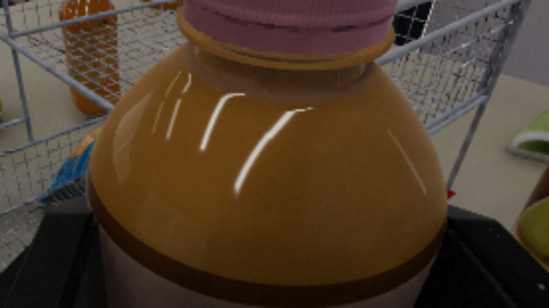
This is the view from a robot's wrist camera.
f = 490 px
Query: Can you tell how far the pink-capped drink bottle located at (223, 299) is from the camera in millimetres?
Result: 63 mm
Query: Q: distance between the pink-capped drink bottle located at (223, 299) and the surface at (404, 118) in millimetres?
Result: 36 mm
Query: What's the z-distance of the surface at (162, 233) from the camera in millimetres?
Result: 64 mm
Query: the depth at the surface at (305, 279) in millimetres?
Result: 63 mm
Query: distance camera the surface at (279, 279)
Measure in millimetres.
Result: 63 mm
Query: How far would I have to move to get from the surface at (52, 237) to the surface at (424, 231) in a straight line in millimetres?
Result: 52 mm
